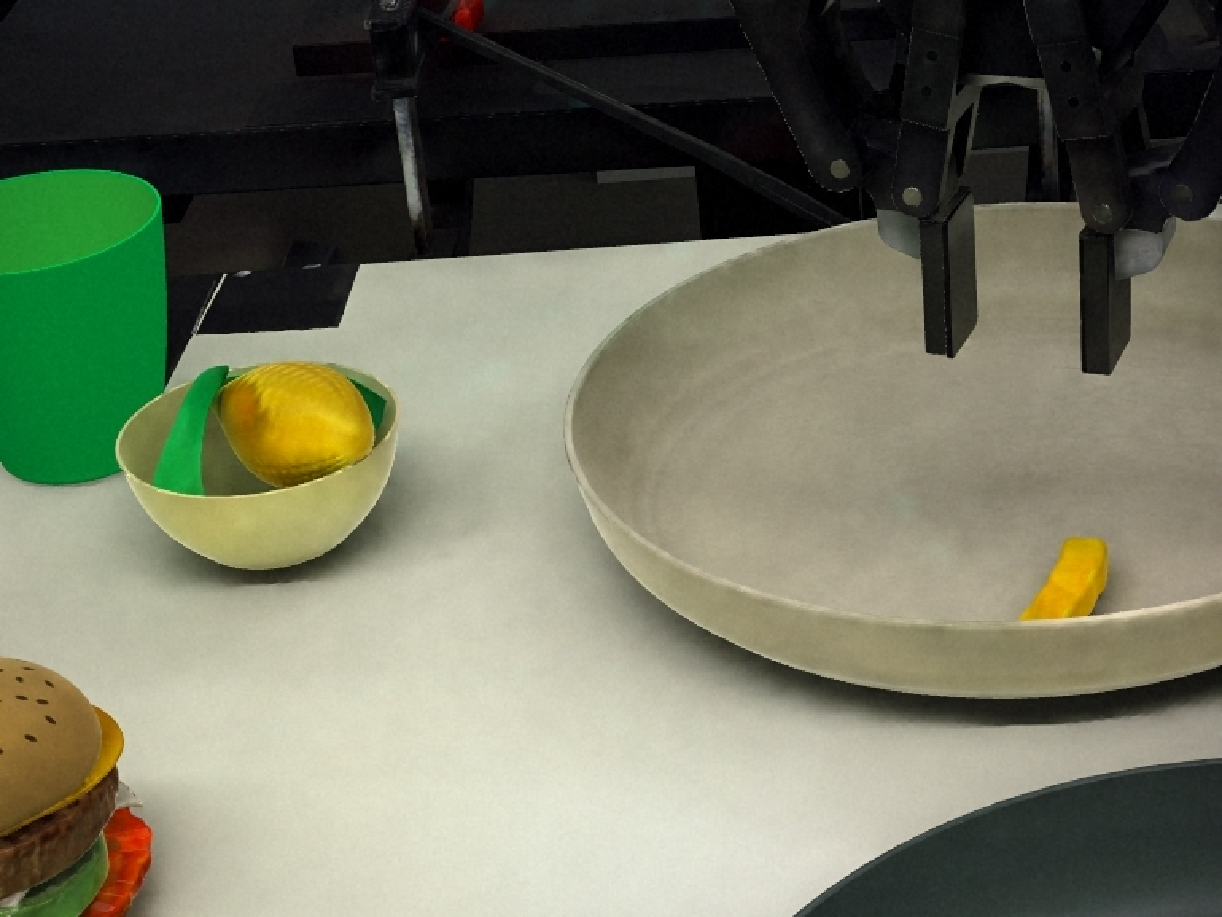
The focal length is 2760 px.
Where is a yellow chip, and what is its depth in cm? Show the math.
Location: (1082, 562)
Opposite edges: (1050, 574), (1096, 601)
Apparent size = √((1096 − 1050)² + (601 − 574)²) = 53 px
Actual size ≈ 1.4 cm
Depth = focal length × actual size ÷ apparent size = 2760 × 1.4 ÷ 53 = 72.9 cm
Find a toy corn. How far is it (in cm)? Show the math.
Location: (338, 414)
Opposite edges: (170, 433), (381, 421)
Apparent size = √((381 − 170)² + (433 − 421)²) = 211 px
Actual size ≈ 6.2 cm
Depth = focal length × actual size ÷ apparent size = 2760 × 6.2 ÷ 211 = 81.1 cm
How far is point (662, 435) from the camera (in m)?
0.821
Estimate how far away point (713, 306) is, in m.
0.855
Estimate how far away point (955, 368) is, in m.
0.851
